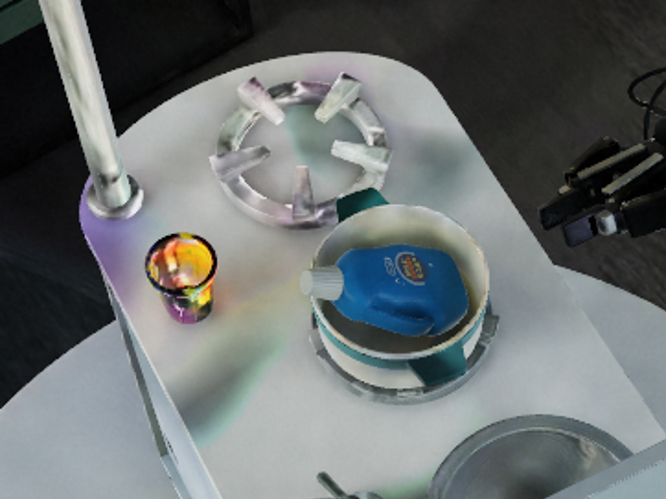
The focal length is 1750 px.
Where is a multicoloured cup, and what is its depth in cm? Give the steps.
Pixel: (184, 277)
Edges: (181, 232), (181, 323)
Size in the image = 323 - 232 = 91 px
Actual size ≈ 7.0 cm
Depth = focal length × actual size / size in the image = 1750 × 7.0 / 91 = 134.6 cm
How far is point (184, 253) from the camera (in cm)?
126.6
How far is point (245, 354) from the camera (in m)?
1.270
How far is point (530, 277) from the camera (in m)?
1.307
